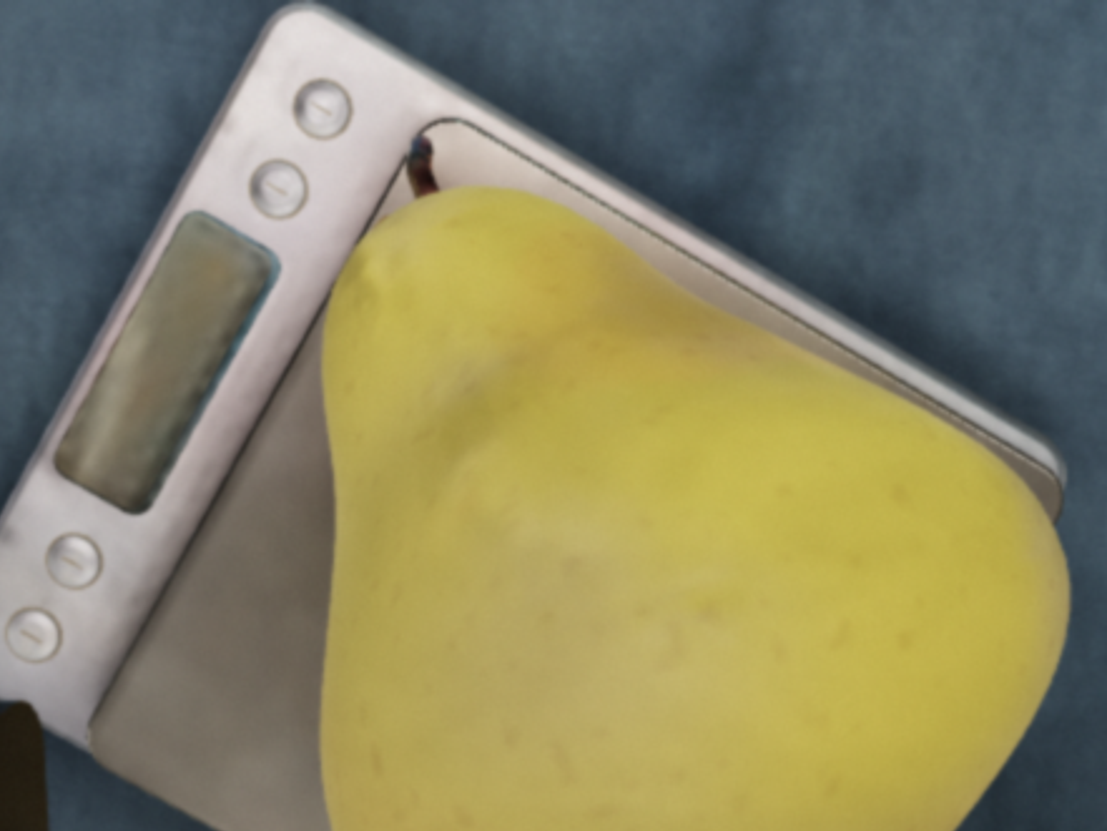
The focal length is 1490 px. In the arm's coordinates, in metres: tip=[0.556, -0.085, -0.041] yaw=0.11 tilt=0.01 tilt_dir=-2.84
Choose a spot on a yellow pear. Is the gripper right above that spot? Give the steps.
Yellow pear: pixel (545, 515)
Where the gripper would land: (616, 778)
Gap right in the image ≈ -0.006 m
Gap up in the image ≈ 0.020 m
Image right, in the arm's axes = (cos(yaw), sin(yaw)) = (cos(0.11), sin(0.11)) = (0.994, 0.110)
Image up, in the arm's axes = (-sin(yaw), cos(yaw)) = (-0.110, 0.994)
Move = gap right × image right + gap up × image up = -0.006 × (0.994, 0.110) + 0.020 × (-0.110, 0.994) = (-0.008, 0.019) m
New position = tip + move = (0.556, -0.085) + (-0.008, 0.019) = (0.548, -0.066) m
Length of the move = √((-0.008)² + 0.019²) = 0.021 m
Lined up (within 0.02 m)? 0.021 ≥ 0.02, so no
